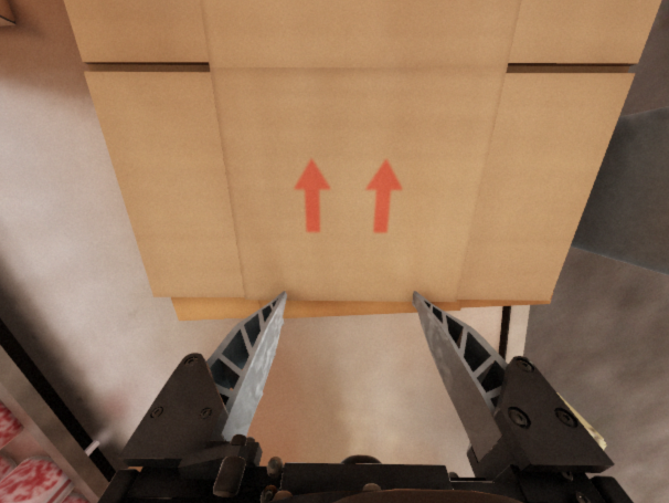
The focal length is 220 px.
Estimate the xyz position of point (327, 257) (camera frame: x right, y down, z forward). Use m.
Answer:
(-0.004, 0.004, 0.140)

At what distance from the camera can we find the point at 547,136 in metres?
0.12

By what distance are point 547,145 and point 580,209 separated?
0.04m

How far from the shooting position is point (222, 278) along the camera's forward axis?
0.15 m

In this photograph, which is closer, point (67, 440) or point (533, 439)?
point (533, 439)

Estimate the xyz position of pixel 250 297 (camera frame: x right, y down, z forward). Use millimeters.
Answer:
(-57, 31, 151)

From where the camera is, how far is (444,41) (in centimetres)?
10.4

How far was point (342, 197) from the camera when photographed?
128 mm

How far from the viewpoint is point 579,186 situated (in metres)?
0.12

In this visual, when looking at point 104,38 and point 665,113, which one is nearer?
point 104,38

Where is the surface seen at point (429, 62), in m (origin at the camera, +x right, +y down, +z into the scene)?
(0.045, -0.089, 0.107)

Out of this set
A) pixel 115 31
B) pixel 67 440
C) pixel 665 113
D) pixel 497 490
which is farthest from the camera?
pixel 67 440

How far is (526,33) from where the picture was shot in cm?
10.3

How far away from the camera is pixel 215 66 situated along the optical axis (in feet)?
0.36

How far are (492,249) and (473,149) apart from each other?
60 mm

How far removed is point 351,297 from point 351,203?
62 mm

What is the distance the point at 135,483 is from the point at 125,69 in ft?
0.56

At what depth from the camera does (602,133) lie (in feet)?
0.38

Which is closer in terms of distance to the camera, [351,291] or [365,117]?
[365,117]

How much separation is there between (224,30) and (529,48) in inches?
5.55

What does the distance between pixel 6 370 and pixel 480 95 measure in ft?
1.47

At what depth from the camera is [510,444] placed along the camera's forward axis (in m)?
0.07

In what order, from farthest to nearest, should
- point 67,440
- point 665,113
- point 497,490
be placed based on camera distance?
point 67,440, point 665,113, point 497,490
